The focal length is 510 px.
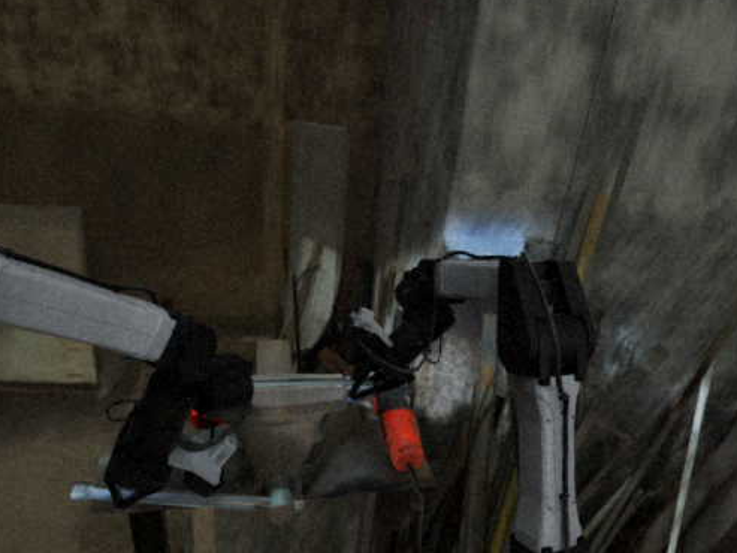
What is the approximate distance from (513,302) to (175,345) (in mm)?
366

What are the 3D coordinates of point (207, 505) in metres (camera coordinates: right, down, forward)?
(-0.214, 0.320, 0.695)

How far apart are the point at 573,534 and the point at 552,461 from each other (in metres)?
0.091

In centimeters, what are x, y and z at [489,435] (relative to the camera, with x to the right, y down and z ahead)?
(26.8, 35.4, 105.7)

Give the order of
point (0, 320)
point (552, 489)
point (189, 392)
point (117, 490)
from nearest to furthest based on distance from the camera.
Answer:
point (0, 320) < point (552, 489) < point (189, 392) < point (117, 490)

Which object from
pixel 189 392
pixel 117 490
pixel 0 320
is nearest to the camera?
pixel 0 320

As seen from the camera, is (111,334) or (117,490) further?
(117,490)

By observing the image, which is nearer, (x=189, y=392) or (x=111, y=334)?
(x=111, y=334)

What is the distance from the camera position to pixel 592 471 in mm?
1213

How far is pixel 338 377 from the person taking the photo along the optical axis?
2.686ft

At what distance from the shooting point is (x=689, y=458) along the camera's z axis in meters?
1.158

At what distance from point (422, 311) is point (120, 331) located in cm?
42.3

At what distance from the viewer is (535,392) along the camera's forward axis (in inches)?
20.45

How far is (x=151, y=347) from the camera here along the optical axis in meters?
0.549

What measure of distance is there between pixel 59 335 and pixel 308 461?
503 mm

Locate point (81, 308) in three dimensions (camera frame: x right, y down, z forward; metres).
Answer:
(-0.256, 0.036, 0.497)

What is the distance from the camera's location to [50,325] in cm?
48.2

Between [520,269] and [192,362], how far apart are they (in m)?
0.375

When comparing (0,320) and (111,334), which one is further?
(111,334)

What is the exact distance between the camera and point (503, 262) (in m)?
0.556

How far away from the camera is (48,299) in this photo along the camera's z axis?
0.476 meters

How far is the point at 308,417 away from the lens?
0.755 meters

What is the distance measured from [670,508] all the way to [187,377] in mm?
1207
